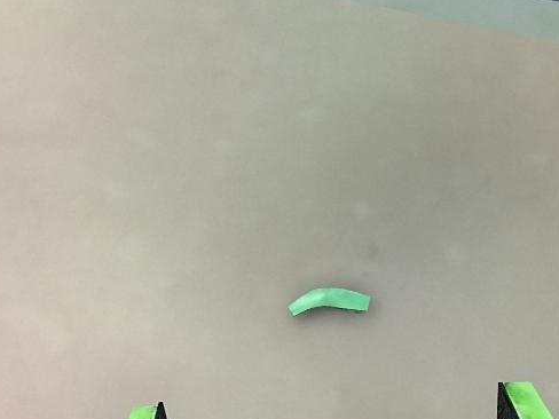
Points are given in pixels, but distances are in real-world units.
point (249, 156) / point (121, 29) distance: 13.7 cm
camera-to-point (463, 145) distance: 29.0 cm
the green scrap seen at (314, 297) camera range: 25.4 cm
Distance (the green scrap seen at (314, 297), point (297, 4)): 20.4 cm
